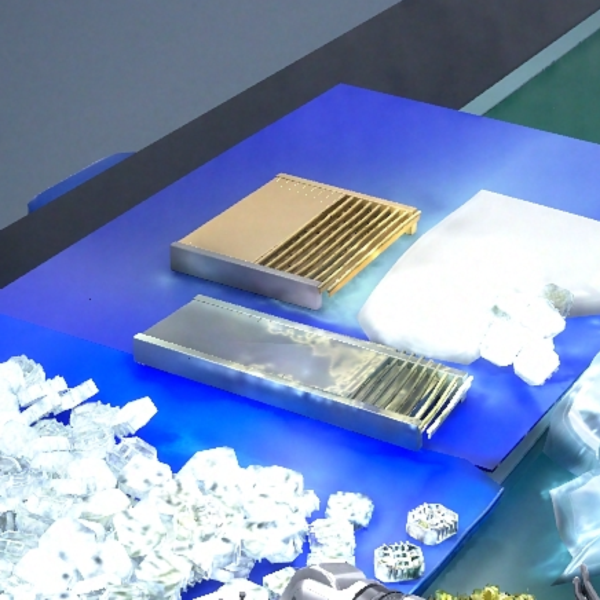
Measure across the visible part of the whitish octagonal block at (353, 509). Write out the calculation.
Actual span ≈ 4.6 cm
Edges: (328, 499), (371, 516)
Apparent span = √((371 − 328)² + (516 − 499)²) = 46 px
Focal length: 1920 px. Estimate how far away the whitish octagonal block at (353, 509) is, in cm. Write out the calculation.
Distance from the camera = focal length × actual span / apparent span = 1920 × 4.6 / 46 = 192.0 cm
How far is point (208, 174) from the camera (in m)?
2.65
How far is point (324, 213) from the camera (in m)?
2.50
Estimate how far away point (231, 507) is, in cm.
186.1
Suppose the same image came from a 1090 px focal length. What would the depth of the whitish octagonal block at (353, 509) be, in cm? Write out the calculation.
Distance from the camera = focal length × actual span / apparent span = 1090 × 4.6 / 46 = 109.0 cm
